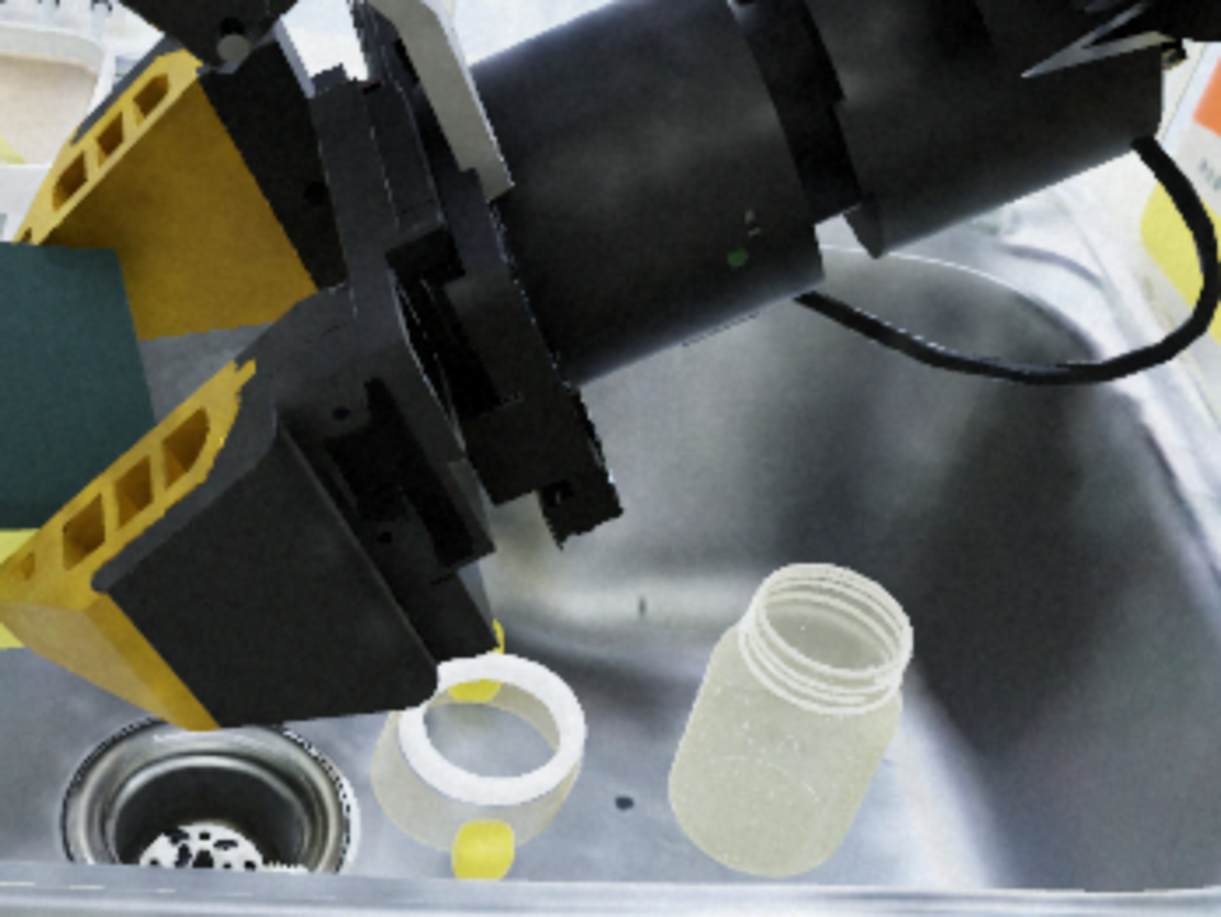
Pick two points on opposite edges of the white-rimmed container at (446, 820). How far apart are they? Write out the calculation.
Physical span ≈ 8.6 cm
Edges: (410, 835), (554, 675)
Span in the image = √((554 − 410)² + (835 − 675)²) = 215 px
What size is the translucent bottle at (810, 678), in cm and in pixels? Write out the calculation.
Physical span ≈ 12.6 cm
Edges: (722, 864), (860, 574)
Span in the image = √((860 − 722)² + (864 − 574)²) = 321 px
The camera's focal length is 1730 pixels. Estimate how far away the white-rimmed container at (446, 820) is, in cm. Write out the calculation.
Depth = focal length × physical span ÷ span in the image = 1730 × 8.6 ÷ 215 = 69.2 cm
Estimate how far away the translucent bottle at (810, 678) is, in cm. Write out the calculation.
Depth = focal length × physical span ÷ span in the image = 1730 × 12.6 ÷ 321 = 67.9 cm
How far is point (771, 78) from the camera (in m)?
0.273
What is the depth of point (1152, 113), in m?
0.273
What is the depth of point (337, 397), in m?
0.237
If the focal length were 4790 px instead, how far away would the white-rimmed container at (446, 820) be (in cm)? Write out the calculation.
Depth = focal length × physical span ÷ span in the image = 4790 × 8.6 ÷ 215 = 191.6 cm
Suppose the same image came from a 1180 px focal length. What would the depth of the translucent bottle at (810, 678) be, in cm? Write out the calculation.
Depth = focal length × physical span ÷ span in the image = 1180 × 12.6 ÷ 321 = 46.3 cm
